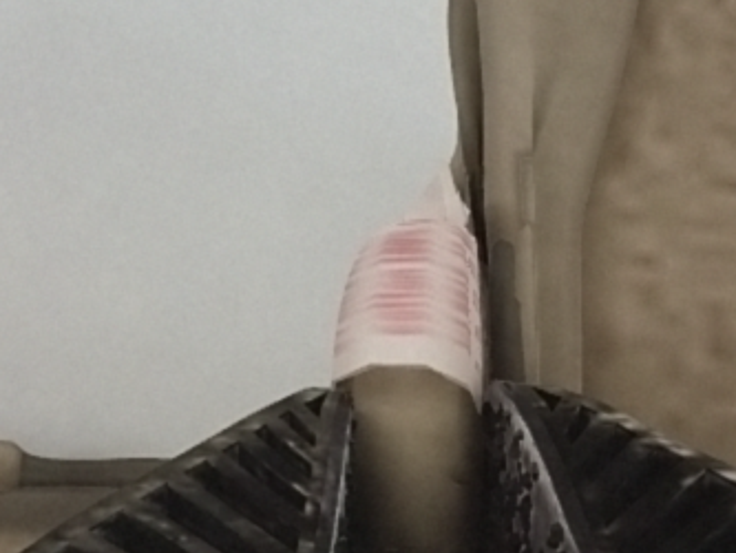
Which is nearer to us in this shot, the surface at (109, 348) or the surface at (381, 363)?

the surface at (381, 363)

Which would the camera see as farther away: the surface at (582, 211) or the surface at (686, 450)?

the surface at (582, 211)

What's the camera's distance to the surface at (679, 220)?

5.6 inches

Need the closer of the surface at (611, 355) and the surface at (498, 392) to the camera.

the surface at (498, 392)

